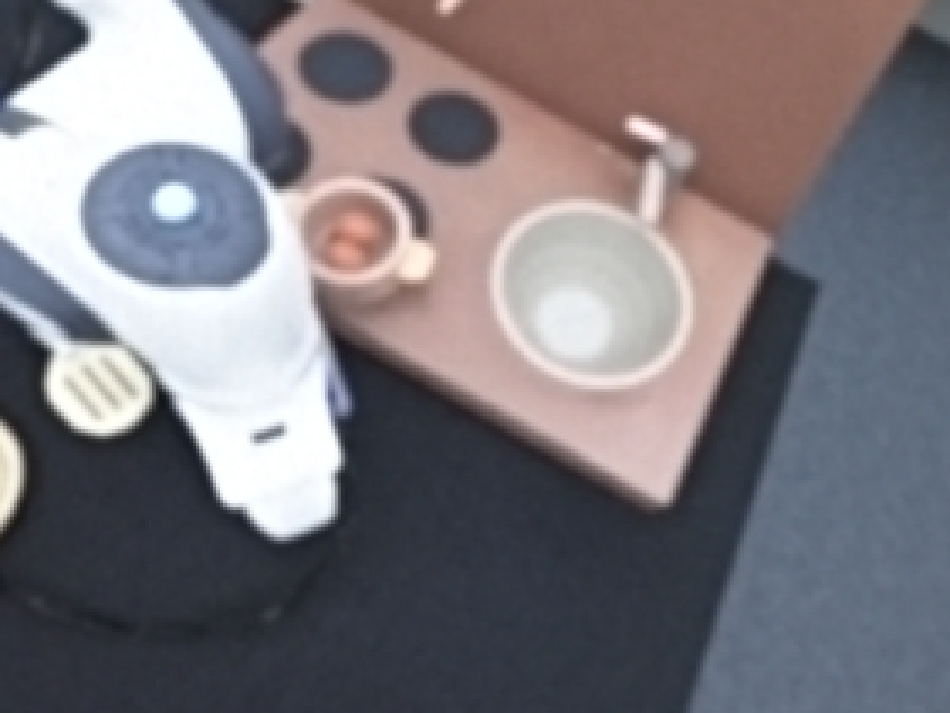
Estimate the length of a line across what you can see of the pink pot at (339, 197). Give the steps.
True span ~ 10.7 cm
Opposite edges: (336, 179), (382, 297)
Apparent span = sqrt((382 - 336)**2 + (297 - 179)**2) = 127 px
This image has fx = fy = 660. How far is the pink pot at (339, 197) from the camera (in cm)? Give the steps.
Distance = focal length * true span / apparent span = 660 * 10.7 / 127 = 55.6 cm
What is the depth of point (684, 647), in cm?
57.8
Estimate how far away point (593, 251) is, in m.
0.739
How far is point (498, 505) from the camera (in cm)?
59.2
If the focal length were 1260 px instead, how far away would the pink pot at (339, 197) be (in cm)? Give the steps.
Distance = focal length * true span / apparent span = 1260 * 10.7 / 127 = 106.2 cm
